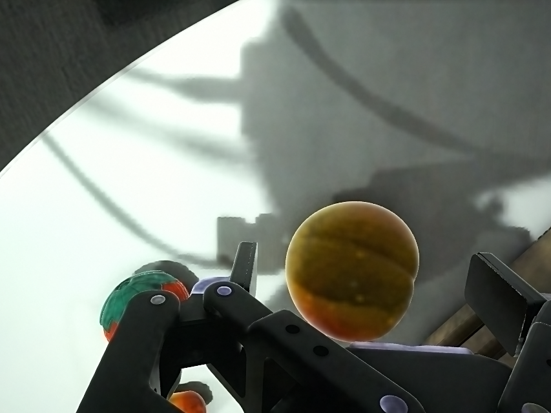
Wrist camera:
Tell me the distance between the spot at pixel (470, 186) and the round fruit at (363, 265). I need it in cm.
=> 9
Say which is nearer to the lens: the spot at pixel (139, 16) or the round fruit at (363, 265).
=> round fruit at (363, 265)
What's the distance to the spot at pixel (371, 209) from the camera position (cm)?
=> 16
Tell me the distance from the viewpoint to the spot at pixel (470, 186). I need it in cm.
=> 20
Can you tell how far the spot at pixel (434, 208) is from the camera (cm)?
=> 20
What's the distance from my viewpoint to the spot at pixel (491, 223) (cm)?
=> 20
quick q: the spot at pixel (135, 116) under 30 centimetres from the cam? Yes or no?
=> yes
Estimate, in the real 3D scene, the distance from the spot at pixel (434, 208) to the spot at pixel (135, 116). I need it in cm.
=> 16
